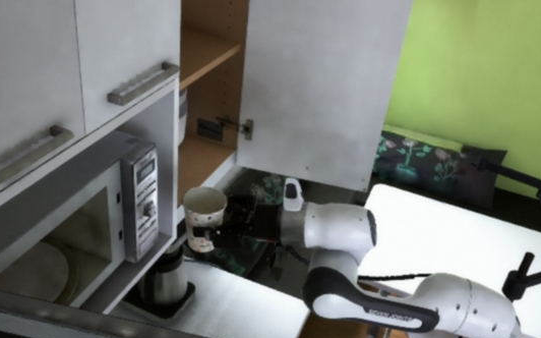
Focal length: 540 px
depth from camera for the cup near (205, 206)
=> roughly 44.4 inches
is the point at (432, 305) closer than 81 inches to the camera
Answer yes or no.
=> yes
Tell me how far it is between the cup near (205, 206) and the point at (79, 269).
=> roughly 11.1 inches
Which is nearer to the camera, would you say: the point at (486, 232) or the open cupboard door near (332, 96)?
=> the open cupboard door near (332, 96)
